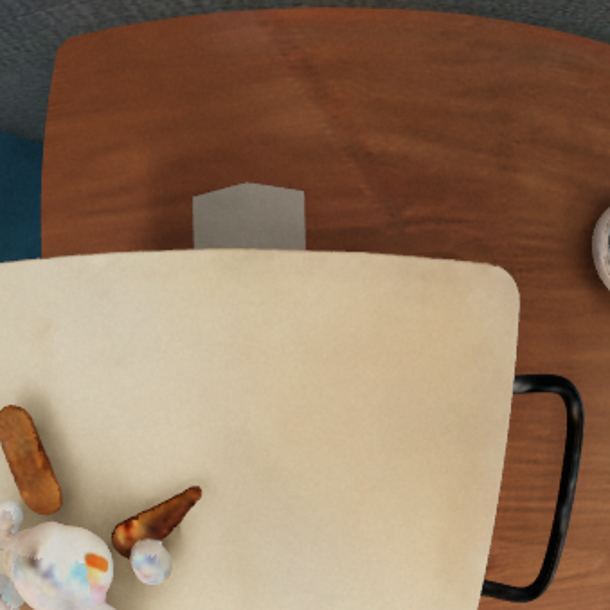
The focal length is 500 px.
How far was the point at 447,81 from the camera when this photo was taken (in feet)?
0.695

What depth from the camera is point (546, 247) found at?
0.212 meters

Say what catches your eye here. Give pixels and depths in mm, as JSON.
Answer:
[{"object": "black drawer handle", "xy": [564, 519], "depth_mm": 170}]

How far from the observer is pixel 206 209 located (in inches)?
8.53

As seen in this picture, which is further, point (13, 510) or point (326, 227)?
point (326, 227)

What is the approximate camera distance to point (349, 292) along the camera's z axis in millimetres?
115

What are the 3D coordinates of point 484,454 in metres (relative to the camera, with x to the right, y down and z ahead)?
(0.045, 0.036, 0.114)

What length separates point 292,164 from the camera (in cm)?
21.5

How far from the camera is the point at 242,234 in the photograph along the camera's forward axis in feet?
0.710

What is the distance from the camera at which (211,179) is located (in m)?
0.217

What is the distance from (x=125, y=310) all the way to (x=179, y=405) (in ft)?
0.088

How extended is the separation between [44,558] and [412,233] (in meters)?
0.184

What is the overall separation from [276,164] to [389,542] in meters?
0.162

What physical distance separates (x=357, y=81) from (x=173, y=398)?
0.168 m

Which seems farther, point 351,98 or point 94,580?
point 351,98

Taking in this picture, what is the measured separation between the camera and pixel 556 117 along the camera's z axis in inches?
8.27

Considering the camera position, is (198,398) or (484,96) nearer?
(198,398)

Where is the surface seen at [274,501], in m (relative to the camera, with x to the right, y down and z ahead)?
(-0.008, 0.048, 0.116)
